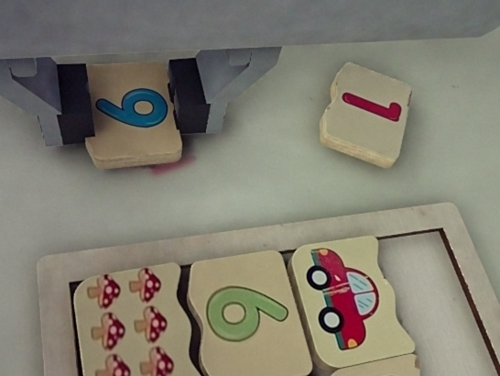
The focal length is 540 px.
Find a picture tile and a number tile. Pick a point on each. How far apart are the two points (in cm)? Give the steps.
Picture tile: at (152, 367), depth: about 13.2 cm
Number tile: at (236, 342), depth: about 13.9 cm
Offset in the image plane: about 2.1 cm
Depth offset = 13.9 - 13.2 = 0.7 cm
Straight-line distance = sqrt(offset in the image plane^2 + depth offset^2) = sqrt(2.1^2 + 0.7^2) = 2.2 cm
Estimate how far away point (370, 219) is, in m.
0.17
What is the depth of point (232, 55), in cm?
13.9
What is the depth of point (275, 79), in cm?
19.3
